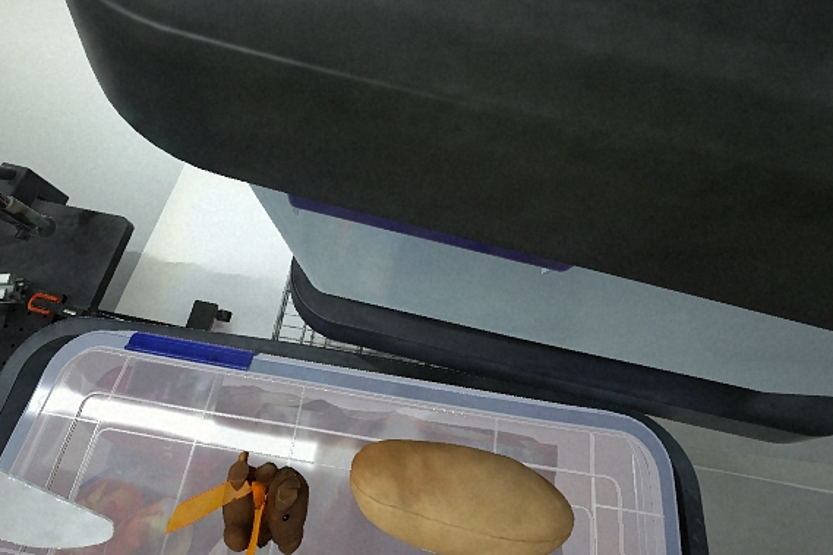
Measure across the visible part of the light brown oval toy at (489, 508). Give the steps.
Real size ≈ 13.4 cm
Edge pixels: (350, 474), (572, 529)
Size in the image = √((572 − 350)² + (529 − 474)²) = 229 px
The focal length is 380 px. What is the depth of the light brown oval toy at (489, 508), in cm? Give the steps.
Depth = focal length × real size ÷ size in the image = 380 × 13.4 ÷ 229 = 22.2 cm
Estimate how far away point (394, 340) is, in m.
0.36
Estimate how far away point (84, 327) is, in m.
0.38
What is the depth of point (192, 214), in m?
1.47
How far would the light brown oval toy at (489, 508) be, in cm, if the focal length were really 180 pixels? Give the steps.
Depth = focal length × real size ÷ size in the image = 180 × 13.4 ÷ 229 = 10.5 cm
